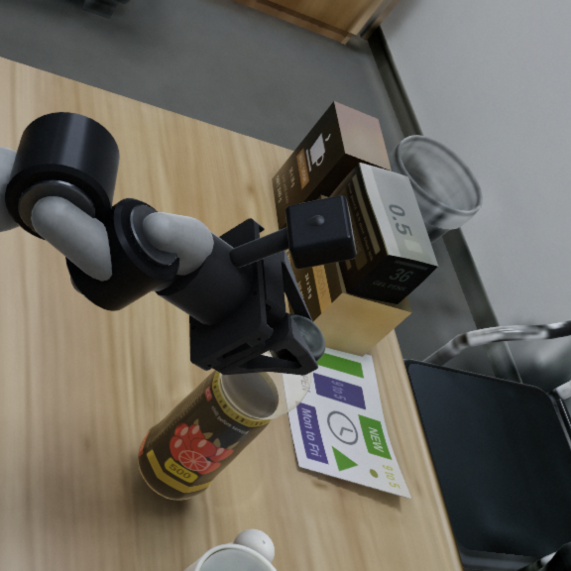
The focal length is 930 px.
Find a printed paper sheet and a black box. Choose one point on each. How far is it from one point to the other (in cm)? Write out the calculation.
Printed paper sheet: pixel (350, 441), depth: about 102.2 cm
Black box: pixel (376, 206), depth: about 101.5 cm
Difference in the image plane: about 26.0 cm
Depth difference = 102.2 - 101.5 = 0.7 cm
Straight-line distance = sqrt(difference in the image plane^2 + depth difference^2) = sqrt(26.0^2 + 0.7^2) = 26.0 cm
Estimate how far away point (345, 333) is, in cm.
108.0
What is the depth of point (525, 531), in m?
1.71
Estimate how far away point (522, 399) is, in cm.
194.5
